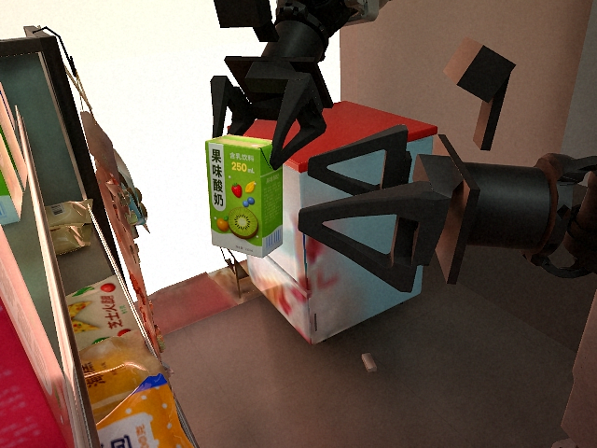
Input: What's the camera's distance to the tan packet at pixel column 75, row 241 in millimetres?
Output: I'd estimate 635 mm.
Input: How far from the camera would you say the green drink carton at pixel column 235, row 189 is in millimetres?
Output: The green drink carton at pixel column 235, row 189 sits about 430 mm away.
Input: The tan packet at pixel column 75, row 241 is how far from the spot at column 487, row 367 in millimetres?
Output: approx 1708 mm
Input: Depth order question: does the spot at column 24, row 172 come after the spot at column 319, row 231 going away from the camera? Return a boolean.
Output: True
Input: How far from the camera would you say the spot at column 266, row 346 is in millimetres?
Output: It's roughly 2027 mm from the lens.
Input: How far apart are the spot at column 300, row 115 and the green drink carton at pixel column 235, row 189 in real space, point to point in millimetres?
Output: Roughly 95 mm in a straight line.
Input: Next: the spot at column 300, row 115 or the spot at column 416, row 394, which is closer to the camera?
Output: That would be the spot at column 300, row 115.
